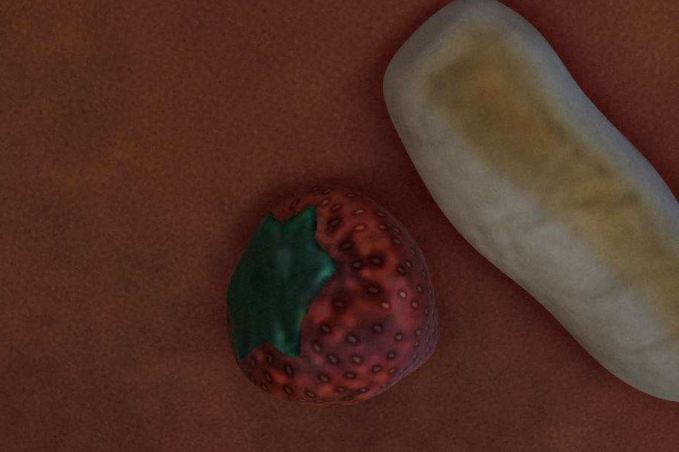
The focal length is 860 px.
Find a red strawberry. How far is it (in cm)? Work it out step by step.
Location: (310, 281)
Edges: (236, 362), (415, 240)
Apparent span = sqrt((415 - 236)^2 + (362 - 240)^2) = 217 px
Physical span ≈ 4.0 cm
Distance from the camera = focal length * physical span / apparent span = 860 * 4.0 / 217 = 15.9 cm
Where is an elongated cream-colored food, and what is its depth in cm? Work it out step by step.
Location: (518, 136)
Edges: (491, 262), (632, 143)
Apparent span = sqrt((632 - 491)^2 + (262 - 143)^2) = 185 px
Physical span ≈ 3.3 cm
Distance from the camera = focal length * physical span / apparent span = 860 * 3.3 / 185 = 15.3 cm
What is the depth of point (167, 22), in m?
0.162
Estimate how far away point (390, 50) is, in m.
0.164
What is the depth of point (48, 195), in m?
0.175
